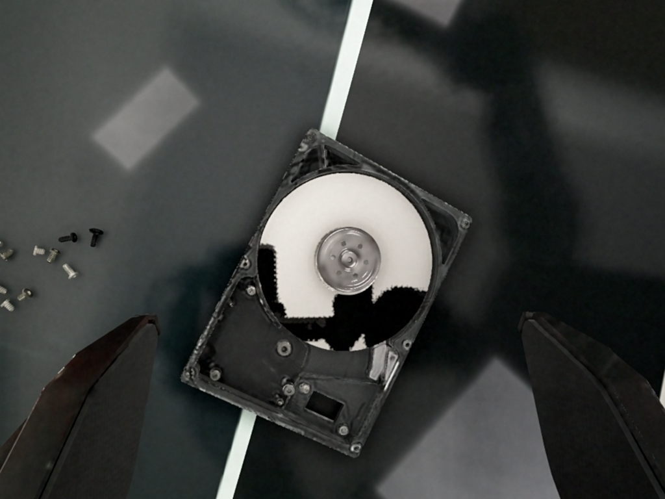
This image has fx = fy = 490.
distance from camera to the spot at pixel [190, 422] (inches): 7
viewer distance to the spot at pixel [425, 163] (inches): 7
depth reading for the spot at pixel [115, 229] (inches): 7
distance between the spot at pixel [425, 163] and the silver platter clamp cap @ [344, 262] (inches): 2
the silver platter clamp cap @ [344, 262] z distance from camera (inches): 7
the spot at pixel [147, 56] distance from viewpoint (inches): 7
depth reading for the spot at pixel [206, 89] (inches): 7
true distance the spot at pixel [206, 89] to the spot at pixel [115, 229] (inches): 2
